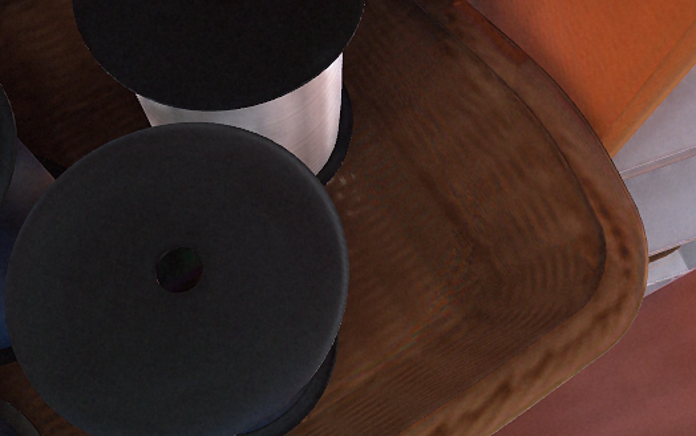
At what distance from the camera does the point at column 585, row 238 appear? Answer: 0.254m
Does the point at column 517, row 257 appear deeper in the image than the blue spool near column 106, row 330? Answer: yep
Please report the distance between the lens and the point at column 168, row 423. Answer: 0.178m
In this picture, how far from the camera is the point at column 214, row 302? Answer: 0.189m
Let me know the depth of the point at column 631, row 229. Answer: 0.240m
